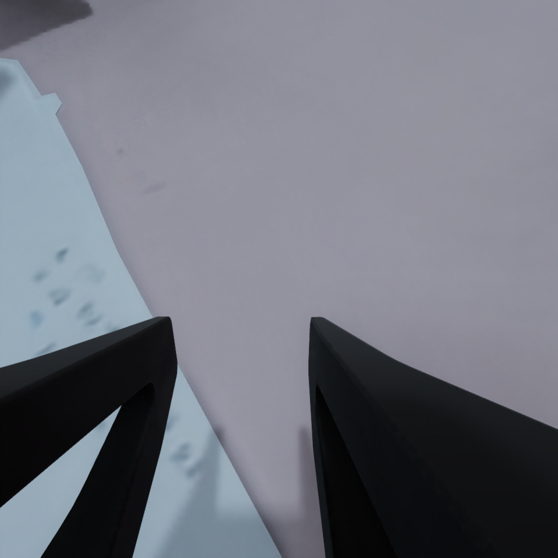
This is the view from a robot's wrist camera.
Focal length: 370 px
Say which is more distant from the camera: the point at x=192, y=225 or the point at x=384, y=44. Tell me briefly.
The more distant is the point at x=384, y=44.
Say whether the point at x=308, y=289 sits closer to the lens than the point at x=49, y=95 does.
Yes
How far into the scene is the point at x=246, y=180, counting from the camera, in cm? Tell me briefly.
About 19.3 centimetres from the camera.
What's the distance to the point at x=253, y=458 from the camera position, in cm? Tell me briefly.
Estimated at 15.0 centimetres.
